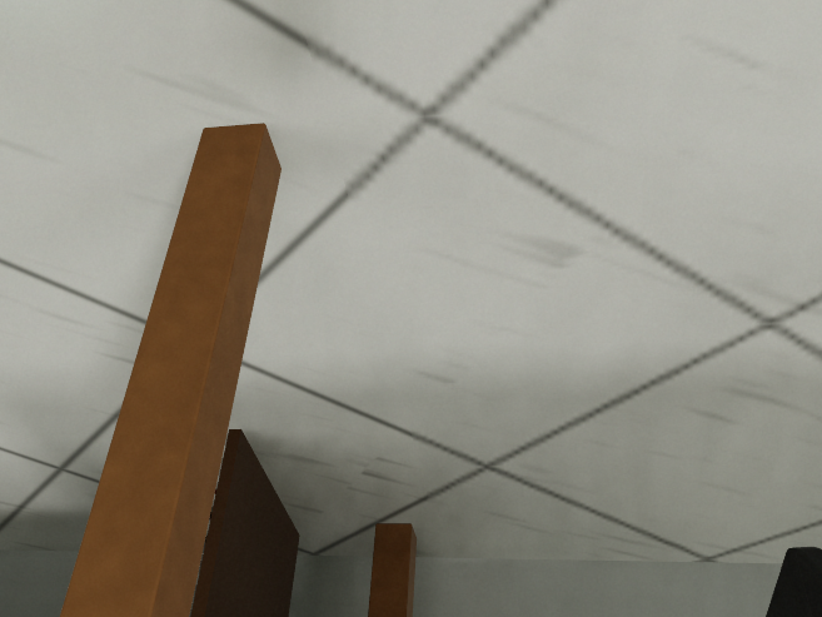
**How far is the point at (113, 616) from where the fingertips are? (in inches)**
roughly 16.2 inches

**Find the left/right offset of the point at (114, 568) relative to the tips of the gripper. (in inches)**
Maybe 5.3 inches to the left.

**The point at (153, 540), left of the hand or right of it?**
Confirmed: left.

**How deep is the point at (153, 540) relative to the fingertips, in the gripper's pointing direction? (in inches)**
That'd be 10.9 inches.

